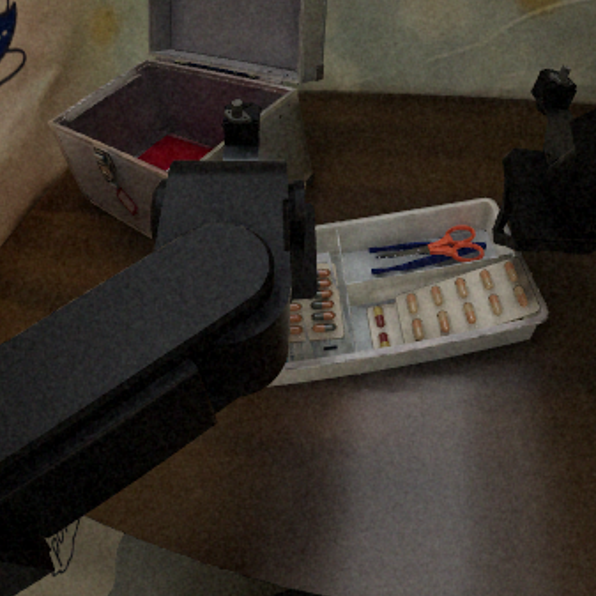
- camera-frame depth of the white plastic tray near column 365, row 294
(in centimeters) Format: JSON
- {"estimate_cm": 42.6}
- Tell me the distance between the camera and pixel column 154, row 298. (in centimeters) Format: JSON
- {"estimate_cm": 18.4}
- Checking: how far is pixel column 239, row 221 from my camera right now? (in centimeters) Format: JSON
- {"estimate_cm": 21.9}
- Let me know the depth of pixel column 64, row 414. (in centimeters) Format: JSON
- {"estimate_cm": 15.8}
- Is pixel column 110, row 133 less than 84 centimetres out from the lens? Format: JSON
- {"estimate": true}
